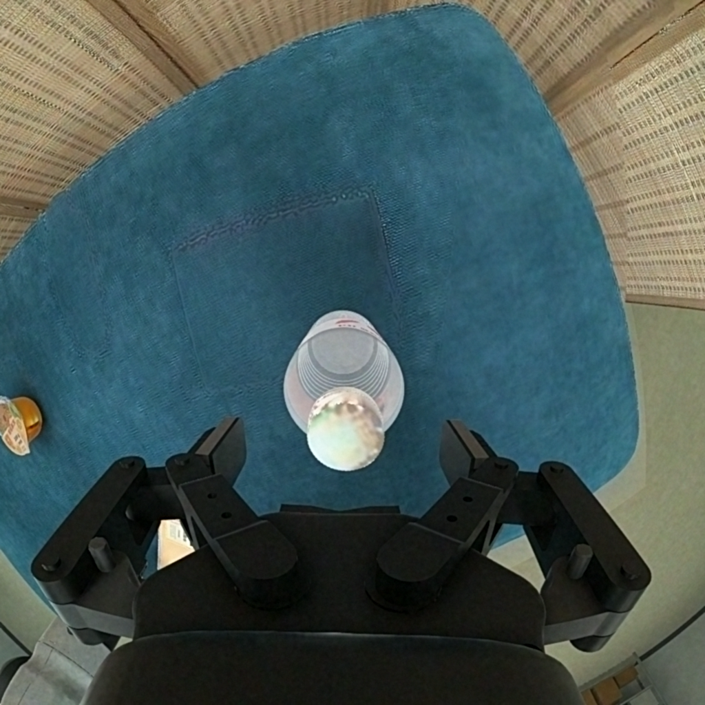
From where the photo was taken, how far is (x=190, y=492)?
75mm

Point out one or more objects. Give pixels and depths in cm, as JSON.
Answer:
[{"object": "orange jelly cup", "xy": [14, 412], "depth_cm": 31.7}]

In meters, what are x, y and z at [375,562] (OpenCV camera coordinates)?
(0.005, 0.044, 0.064)

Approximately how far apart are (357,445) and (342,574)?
2.99 inches

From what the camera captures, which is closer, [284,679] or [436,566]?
[284,679]

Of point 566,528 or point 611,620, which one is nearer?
point 611,620

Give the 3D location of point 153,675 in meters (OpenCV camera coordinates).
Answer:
(-0.018, 0.030, 0.018)

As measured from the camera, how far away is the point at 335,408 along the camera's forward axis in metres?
0.132

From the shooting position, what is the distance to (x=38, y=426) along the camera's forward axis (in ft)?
1.185

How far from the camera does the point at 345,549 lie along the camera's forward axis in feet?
0.222

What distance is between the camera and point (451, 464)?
0.418 ft

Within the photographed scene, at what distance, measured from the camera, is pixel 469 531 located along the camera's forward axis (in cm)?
6.4

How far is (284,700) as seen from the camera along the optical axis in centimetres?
1.7

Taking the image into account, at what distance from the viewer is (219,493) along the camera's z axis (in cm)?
7.6

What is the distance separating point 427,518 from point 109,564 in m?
0.075

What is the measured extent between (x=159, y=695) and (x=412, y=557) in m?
0.048

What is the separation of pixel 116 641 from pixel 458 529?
475mm

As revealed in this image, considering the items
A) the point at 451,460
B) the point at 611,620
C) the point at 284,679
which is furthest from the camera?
the point at 451,460
